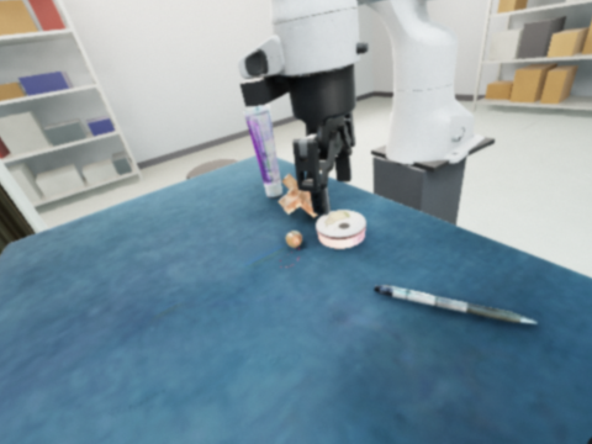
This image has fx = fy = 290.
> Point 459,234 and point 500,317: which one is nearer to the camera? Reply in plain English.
In the depth comparison of point 459,234 and point 500,317, the closer one is point 500,317.
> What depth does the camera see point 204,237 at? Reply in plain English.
The distance between the lens and point 204,237 is 19.0 in.
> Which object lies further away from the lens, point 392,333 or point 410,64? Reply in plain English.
Between point 392,333 and point 410,64, the greater distance from the camera belongs to point 410,64.
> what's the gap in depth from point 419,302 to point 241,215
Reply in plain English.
Depth-wise, point 241,215 exceeds point 419,302 by 8.8 in.
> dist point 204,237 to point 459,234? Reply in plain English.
As the crow flies, point 204,237 to point 459,234 is 15.1 in.
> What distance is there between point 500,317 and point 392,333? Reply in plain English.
Measured point to point, point 500,317 and point 392,333 are 3.9 in apart.
